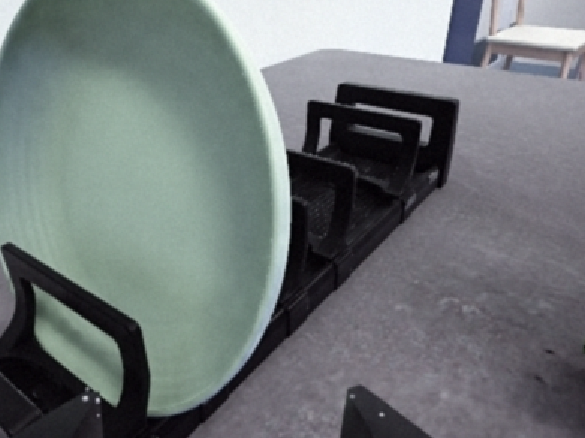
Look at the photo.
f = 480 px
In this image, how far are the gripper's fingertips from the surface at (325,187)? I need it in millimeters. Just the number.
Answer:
363
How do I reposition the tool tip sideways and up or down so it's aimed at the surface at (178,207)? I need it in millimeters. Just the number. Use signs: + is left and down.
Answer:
26, -3
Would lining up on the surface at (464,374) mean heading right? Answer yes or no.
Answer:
Yes
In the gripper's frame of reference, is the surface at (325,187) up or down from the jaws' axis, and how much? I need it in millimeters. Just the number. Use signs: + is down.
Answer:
28
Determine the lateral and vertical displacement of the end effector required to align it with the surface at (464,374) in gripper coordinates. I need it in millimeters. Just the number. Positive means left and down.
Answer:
-122, 94
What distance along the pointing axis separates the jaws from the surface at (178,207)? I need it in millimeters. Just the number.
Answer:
145
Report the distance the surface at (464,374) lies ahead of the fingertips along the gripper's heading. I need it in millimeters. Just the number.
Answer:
162
